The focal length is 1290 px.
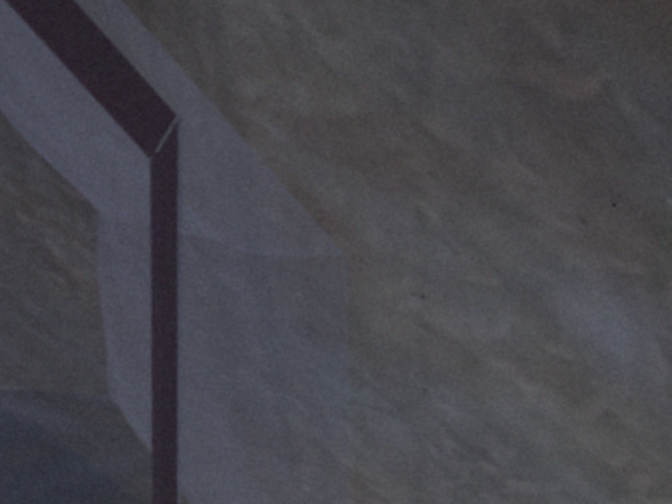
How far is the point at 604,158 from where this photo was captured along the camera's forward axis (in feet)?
0.968

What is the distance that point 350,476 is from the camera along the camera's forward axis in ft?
1.663

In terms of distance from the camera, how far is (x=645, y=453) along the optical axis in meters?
0.370

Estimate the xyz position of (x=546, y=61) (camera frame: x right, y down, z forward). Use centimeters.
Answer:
(4.6, -4.2, 28.5)

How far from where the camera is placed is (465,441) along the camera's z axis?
43.0cm

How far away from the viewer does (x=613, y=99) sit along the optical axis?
0.280m

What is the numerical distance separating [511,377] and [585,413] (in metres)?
0.025

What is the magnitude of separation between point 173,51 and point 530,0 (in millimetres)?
130

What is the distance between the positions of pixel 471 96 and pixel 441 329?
10.1cm

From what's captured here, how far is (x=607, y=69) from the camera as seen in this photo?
27.6 cm

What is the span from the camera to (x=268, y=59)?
346 millimetres

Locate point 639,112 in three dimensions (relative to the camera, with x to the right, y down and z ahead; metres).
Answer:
(0.066, -0.030, 0.279)

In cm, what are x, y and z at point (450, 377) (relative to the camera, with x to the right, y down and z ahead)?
(3.6, 4.0, 40.6)

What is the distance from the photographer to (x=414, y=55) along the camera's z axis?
31.0 cm

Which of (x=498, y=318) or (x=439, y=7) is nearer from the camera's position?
(x=439, y=7)

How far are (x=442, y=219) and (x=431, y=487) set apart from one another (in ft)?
0.505

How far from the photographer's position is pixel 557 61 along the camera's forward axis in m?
0.283

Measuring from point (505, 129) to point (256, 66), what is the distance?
0.078 m

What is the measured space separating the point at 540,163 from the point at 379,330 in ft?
0.388

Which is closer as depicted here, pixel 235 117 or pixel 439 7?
pixel 439 7
